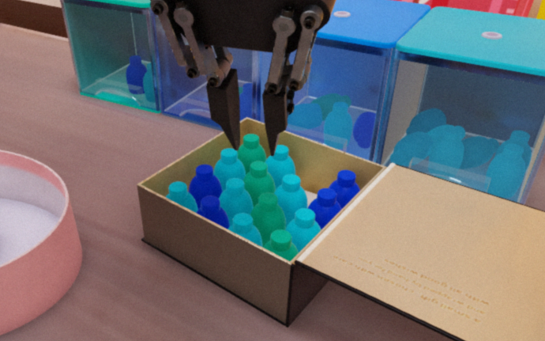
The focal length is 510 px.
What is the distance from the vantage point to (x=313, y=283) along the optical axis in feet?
1.080

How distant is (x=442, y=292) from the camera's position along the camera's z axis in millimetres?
270

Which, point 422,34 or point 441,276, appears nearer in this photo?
point 441,276

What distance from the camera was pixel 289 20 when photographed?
242 mm

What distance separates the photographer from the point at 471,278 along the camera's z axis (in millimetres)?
279

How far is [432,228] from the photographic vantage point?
1.029 ft

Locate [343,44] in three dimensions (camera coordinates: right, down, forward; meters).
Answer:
(0.056, -0.101, 0.421)

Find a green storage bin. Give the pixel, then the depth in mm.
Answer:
(119, 51), 537 mm

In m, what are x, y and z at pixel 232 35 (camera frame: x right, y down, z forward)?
(-0.021, -0.069, 0.264)

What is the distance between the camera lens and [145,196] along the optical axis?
0.348 metres

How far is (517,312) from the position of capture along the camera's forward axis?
259 millimetres

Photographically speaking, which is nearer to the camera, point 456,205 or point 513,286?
point 513,286

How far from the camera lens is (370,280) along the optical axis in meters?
0.275

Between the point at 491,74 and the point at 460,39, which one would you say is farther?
the point at 460,39

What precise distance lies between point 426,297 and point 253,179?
15.9cm

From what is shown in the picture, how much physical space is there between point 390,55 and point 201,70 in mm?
187

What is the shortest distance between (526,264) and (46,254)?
10.98 inches

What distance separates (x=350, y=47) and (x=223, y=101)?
0.158 m
